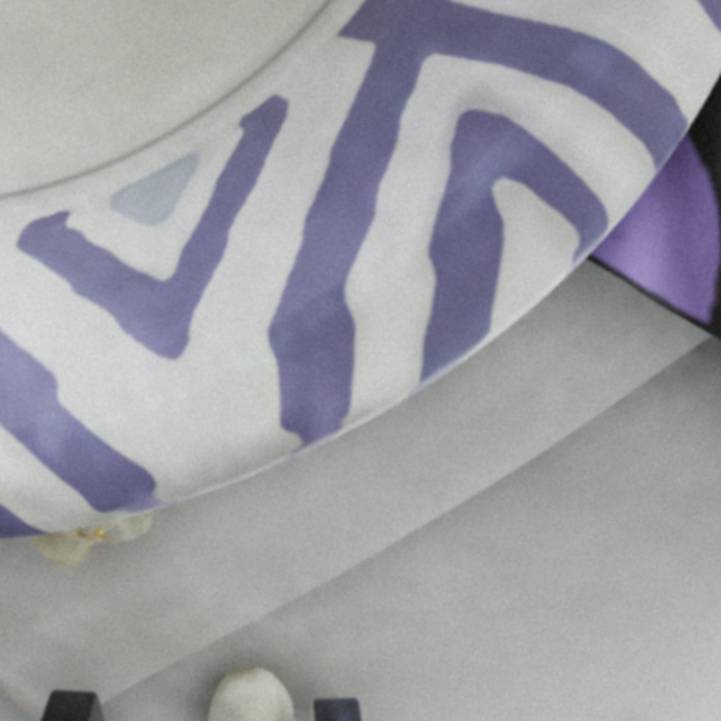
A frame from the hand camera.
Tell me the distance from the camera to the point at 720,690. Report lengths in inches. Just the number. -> 4.7
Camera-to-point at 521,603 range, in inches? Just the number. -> 3.9
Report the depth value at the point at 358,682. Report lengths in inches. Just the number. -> 4.0
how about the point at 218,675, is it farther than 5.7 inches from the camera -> Nope
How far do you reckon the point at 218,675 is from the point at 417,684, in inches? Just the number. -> 1.4
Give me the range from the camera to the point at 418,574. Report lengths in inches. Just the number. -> 3.7
